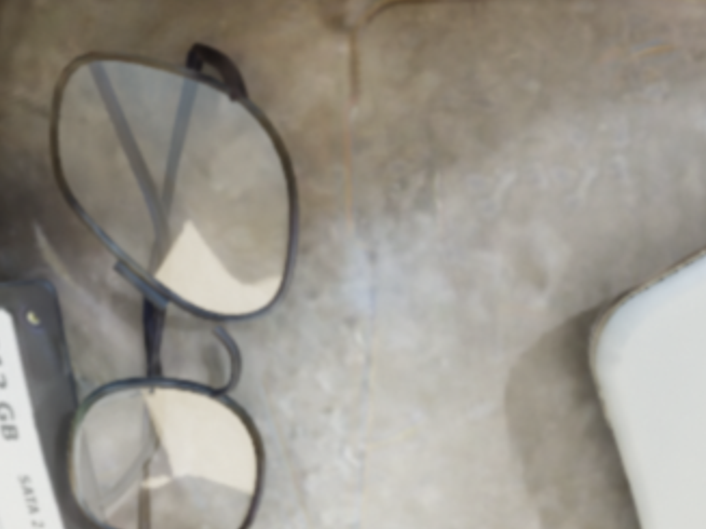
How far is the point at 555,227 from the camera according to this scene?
13.7 cm

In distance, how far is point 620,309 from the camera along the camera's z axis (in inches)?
4.74

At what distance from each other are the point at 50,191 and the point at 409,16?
99 millimetres

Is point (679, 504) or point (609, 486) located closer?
point (679, 504)

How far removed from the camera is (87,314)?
150 millimetres

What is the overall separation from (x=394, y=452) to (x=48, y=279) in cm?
9.9

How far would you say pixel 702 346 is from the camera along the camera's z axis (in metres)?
0.12

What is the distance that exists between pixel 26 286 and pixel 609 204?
146 millimetres

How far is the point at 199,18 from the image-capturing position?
0.442ft

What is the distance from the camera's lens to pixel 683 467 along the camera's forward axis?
0.12 meters

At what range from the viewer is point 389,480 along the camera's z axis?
14.9 cm

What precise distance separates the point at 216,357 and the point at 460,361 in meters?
0.06

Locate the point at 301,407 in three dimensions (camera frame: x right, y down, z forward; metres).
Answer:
(-0.012, 0.034, 0.148)

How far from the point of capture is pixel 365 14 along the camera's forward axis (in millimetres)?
132

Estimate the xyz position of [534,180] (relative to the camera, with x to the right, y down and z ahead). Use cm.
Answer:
(4.1, -1.8, 13.5)
